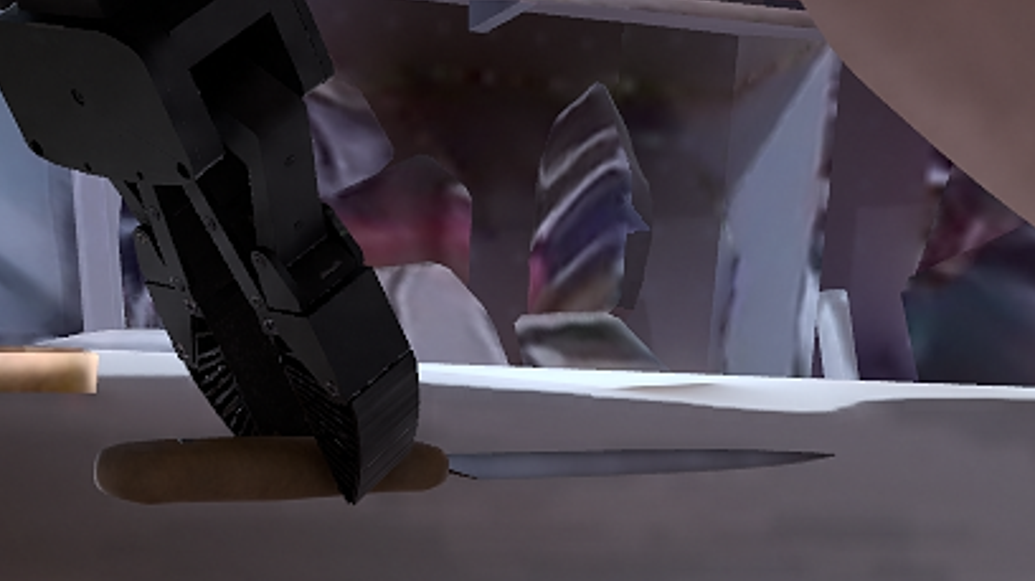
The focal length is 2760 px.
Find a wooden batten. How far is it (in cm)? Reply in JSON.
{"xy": [57, 374], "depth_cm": 121.7}
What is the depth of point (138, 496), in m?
0.757
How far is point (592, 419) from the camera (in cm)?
131.3
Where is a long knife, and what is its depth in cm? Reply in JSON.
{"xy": [163, 485], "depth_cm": 75.9}
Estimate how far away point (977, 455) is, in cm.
133.0
